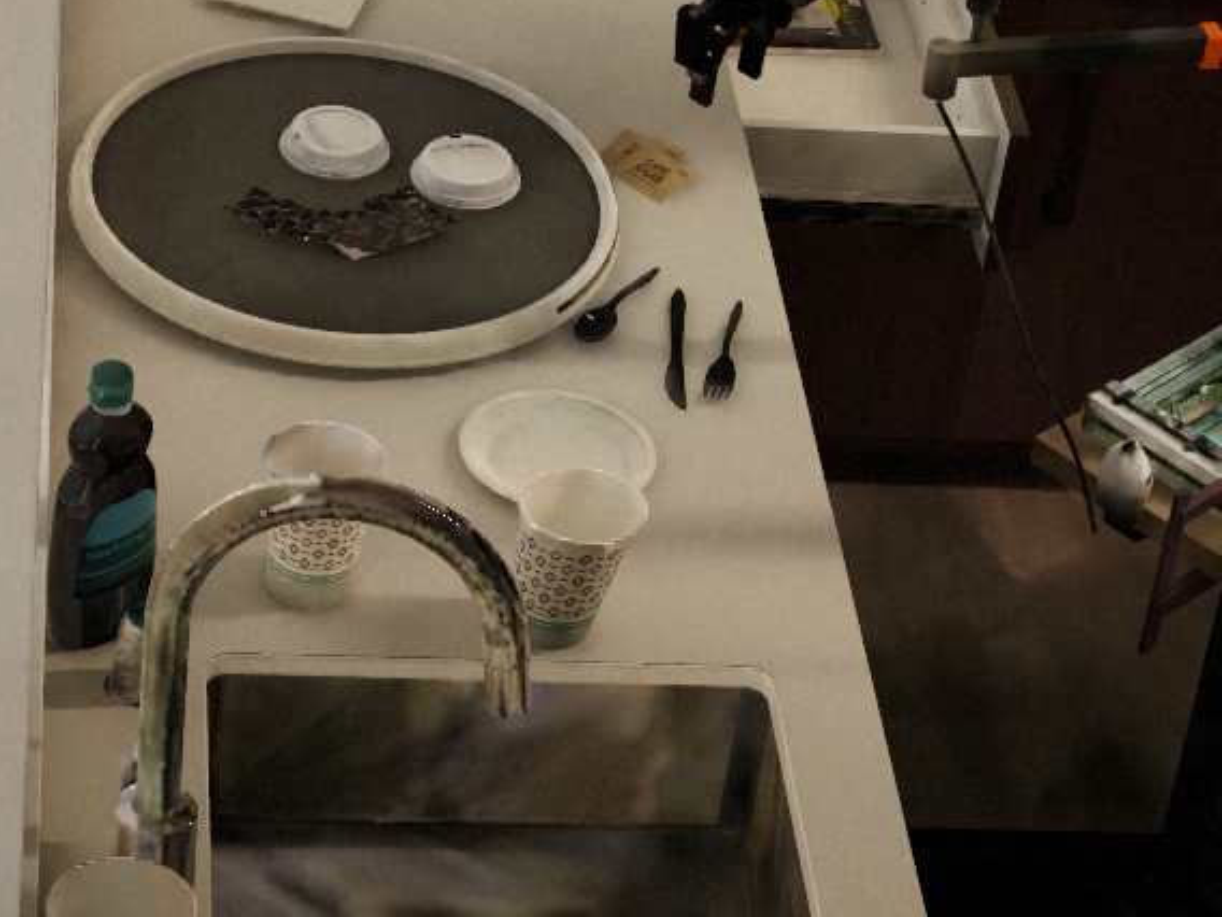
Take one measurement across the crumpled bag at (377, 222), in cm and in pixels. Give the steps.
Real span ≈ 16.3 cm
Endpoints: (256, 224), (455, 221)
Span in the image = √((455 - 256)² + (224 - 221)²) = 199 px
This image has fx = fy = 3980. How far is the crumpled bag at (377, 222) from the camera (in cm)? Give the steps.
Depth = focal length × real span / span in the image = 3980 × 16.3 / 199 = 326.0 cm
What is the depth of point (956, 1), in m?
3.827
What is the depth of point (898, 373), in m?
4.380
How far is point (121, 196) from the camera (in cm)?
324.5
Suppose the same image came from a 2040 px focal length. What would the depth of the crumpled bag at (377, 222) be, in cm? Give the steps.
Depth = focal length × real span / span in the image = 2040 × 16.3 / 199 = 167.1 cm
